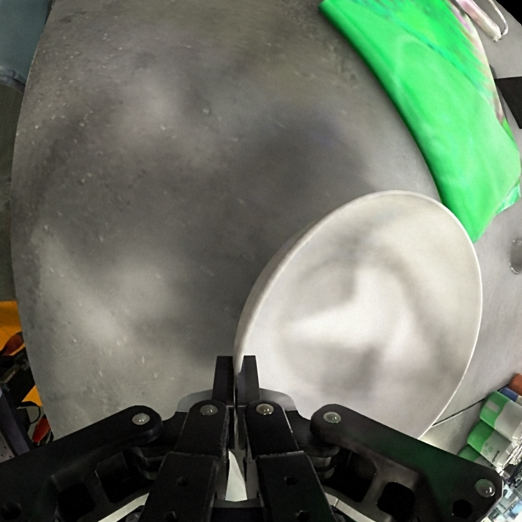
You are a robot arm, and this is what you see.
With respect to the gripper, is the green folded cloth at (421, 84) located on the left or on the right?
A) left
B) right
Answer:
B)
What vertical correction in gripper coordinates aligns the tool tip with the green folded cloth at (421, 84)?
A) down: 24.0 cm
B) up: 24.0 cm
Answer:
B)
